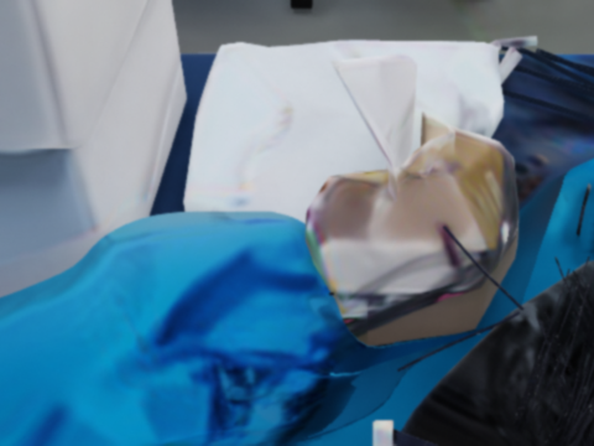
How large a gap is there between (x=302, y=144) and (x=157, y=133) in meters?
0.094

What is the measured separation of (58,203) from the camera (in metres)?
0.619

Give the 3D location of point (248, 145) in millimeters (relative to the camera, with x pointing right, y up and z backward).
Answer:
(-31, 49, -727)

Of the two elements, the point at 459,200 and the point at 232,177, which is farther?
the point at 232,177

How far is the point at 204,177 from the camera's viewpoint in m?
0.704

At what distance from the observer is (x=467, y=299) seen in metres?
0.620

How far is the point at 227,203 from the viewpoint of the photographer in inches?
27.16

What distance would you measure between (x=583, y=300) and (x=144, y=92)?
305mm

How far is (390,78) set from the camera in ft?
2.171

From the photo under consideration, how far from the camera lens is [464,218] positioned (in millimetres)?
624

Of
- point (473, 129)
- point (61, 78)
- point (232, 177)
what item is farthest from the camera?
point (473, 129)

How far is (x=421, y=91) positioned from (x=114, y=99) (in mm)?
238

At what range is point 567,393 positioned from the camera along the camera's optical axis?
0.518m

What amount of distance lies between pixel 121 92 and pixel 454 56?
0.277 m

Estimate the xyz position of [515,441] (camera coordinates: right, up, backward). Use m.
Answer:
(0.094, -0.094, -0.492)

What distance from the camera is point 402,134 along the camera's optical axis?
0.696 metres

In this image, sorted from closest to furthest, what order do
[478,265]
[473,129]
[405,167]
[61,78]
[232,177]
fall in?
1. [61,78]
2. [478,265]
3. [405,167]
4. [232,177]
5. [473,129]

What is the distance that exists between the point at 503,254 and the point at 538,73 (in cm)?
23.1

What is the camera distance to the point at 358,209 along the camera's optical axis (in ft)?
2.062

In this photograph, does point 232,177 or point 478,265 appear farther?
point 232,177

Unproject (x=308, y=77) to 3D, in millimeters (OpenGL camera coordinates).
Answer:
(8, 99, -786)

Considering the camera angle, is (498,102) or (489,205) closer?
(489,205)

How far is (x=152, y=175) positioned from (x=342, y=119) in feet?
0.425
